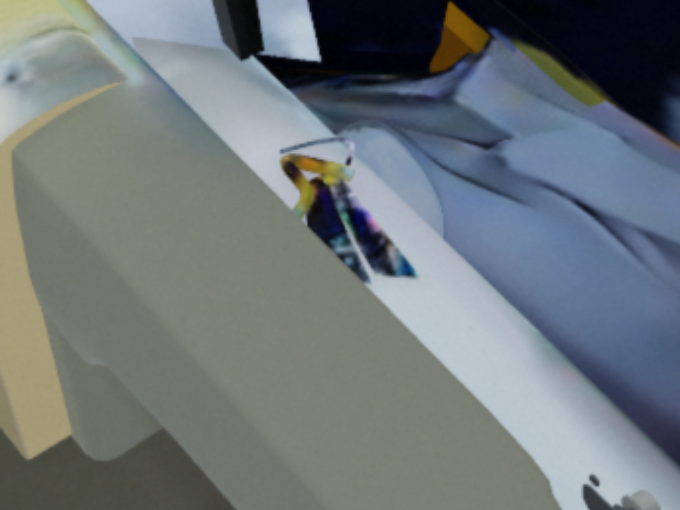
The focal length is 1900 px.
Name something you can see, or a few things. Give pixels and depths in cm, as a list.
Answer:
- small yellow handled snips (330,190): 99.6 cm

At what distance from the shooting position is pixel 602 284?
1.078m

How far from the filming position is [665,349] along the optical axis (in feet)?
3.439

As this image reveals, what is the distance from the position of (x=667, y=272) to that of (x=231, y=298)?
1.550ft

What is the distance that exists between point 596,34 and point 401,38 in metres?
0.139

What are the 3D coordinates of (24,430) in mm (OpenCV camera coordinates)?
(-145, 81, 872)

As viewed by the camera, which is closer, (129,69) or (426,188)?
(129,69)

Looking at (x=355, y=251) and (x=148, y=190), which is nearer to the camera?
(x=148, y=190)

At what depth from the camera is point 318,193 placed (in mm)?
991

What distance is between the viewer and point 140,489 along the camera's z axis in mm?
890

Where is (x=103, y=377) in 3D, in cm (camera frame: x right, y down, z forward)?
(-10.5, 5.4, 84.4)

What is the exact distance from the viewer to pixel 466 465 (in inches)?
25.33

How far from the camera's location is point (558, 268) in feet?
3.544

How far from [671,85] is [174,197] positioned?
0.671 m

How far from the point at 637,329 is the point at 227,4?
0.325m

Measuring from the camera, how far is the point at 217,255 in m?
0.697

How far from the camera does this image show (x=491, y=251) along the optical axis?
1082 millimetres

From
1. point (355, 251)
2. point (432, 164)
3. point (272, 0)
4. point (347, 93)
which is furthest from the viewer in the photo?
point (347, 93)
